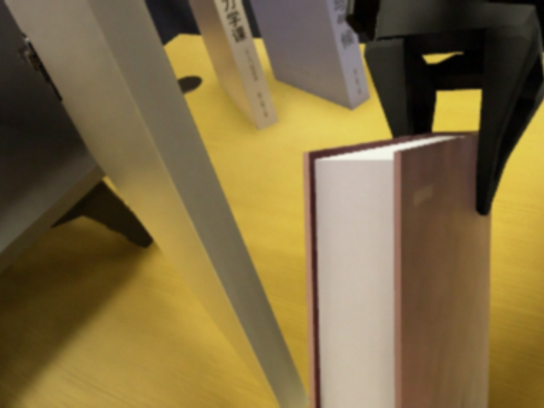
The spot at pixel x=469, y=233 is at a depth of 257 millimetres.
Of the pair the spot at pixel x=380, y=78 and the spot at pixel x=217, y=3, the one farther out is the spot at pixel x=217, y=3.
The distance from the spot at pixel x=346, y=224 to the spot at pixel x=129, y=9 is 90 millimetres.
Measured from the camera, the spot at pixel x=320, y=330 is 188 millimetres away.
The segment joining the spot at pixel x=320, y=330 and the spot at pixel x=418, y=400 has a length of 39 millimetres.
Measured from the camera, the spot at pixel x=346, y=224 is 179 millimetres away.
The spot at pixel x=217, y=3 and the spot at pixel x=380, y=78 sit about 455 millimetres from each other.
